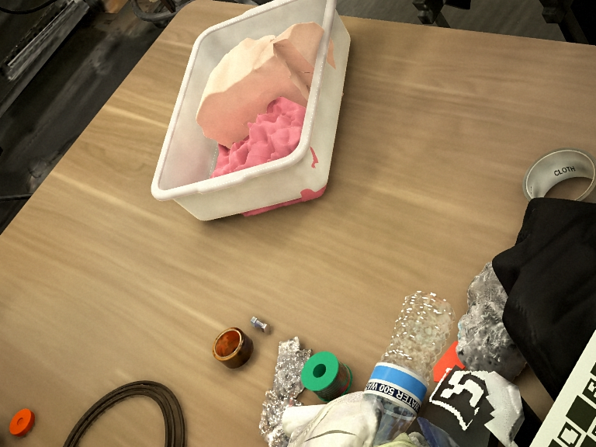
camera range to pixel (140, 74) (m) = 1.7
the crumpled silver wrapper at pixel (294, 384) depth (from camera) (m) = 1.1
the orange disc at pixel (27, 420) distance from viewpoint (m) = 1.3
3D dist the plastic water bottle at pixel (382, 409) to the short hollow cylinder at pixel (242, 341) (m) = 0.3
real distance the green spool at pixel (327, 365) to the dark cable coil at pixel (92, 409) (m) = 0.4
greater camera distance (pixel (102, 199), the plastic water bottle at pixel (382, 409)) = pixel (102, 199)
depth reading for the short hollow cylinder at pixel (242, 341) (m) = 1.2
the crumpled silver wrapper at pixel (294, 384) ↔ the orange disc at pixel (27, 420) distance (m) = 0.4
